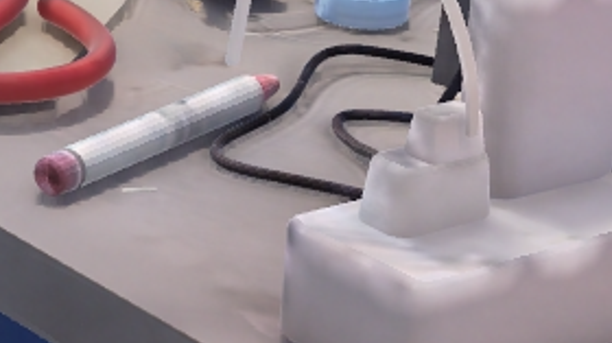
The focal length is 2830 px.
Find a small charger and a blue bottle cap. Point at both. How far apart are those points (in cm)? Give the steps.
Small charger: at (398, 195), depth ~ 68.6 cm
Blue bottle cap: at (374, 12), depth ~ 94.4 cm
Offset in the image plane ~ 6.7 cm
Depth offset = 94.4 - 68.6 = 25.8 cm
Total distance = sqrt(offset in the image plane**2 + depth offset**2) = sqrt(6.7**2 + 25.8**2) = 26.7 cm
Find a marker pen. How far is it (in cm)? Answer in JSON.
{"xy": [213, 105], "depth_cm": 83.3}
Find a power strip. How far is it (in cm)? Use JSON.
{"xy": [556, 258], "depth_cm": 69.1}
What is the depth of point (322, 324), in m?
0.690
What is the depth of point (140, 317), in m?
0.717
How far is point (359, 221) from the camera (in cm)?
69.7
